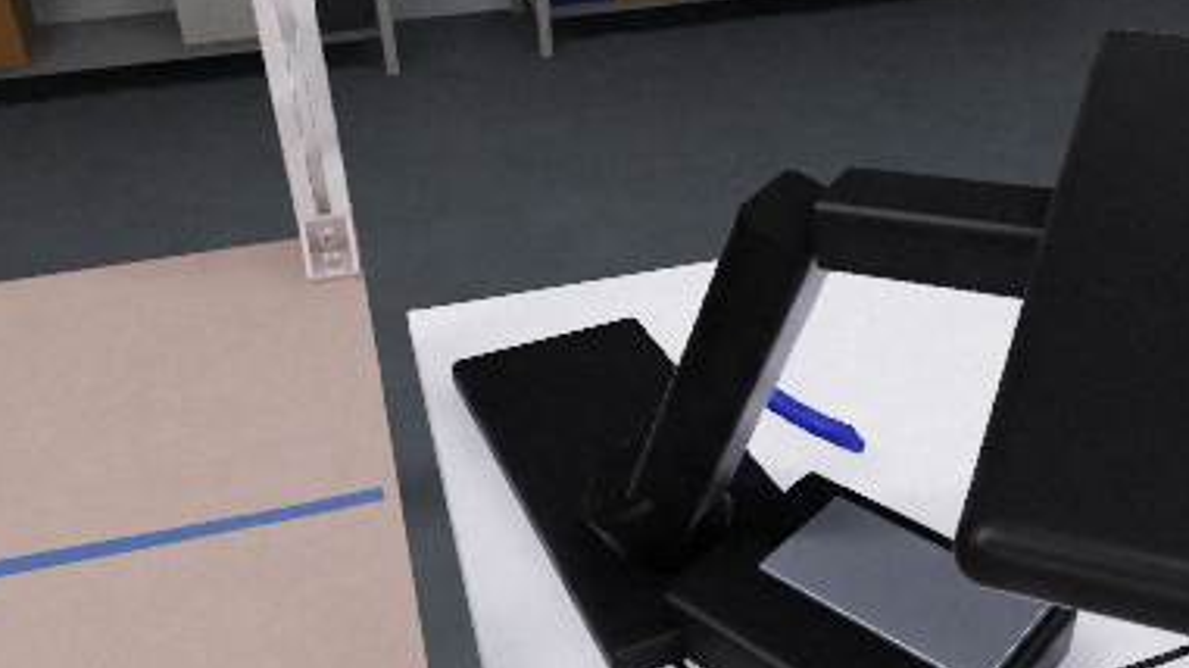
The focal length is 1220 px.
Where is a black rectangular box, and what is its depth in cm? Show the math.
Location: (875, 569)
Opposite edges: (796, 533), (1016, 650)
Size in the image = sqrt((1016 - 796)^2 + (650 - 533)^2) = 249 px
True size: about 11.4 cm
Distance = focal length * true size / size in the image = 1220 * 11.4 / 249 = 55.9 cm
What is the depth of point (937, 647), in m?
0.51
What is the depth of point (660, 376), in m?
0.72
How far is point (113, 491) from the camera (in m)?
0.52
